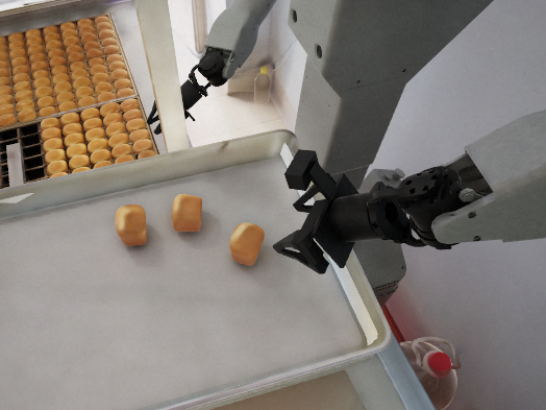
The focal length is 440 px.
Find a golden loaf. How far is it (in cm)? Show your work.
Pixel: (248, 237)
Edges: (239, 262), (252, 223)
Span in the image = sqrt((252 - 239)^2 + (262 - 223)^2) = 41 px
Real span: about 6.4 cm
Distance from the camera = focal length * real span / span in the image = 440 * 6.4 / 41 = 68.7 cm
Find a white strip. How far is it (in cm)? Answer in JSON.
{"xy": [344, 279], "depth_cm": 65.7}
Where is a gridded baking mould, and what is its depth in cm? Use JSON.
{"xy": [126, 65], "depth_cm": 156.8}
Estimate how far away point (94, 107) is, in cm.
144.4
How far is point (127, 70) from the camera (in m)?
1.554
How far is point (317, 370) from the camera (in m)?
0.570
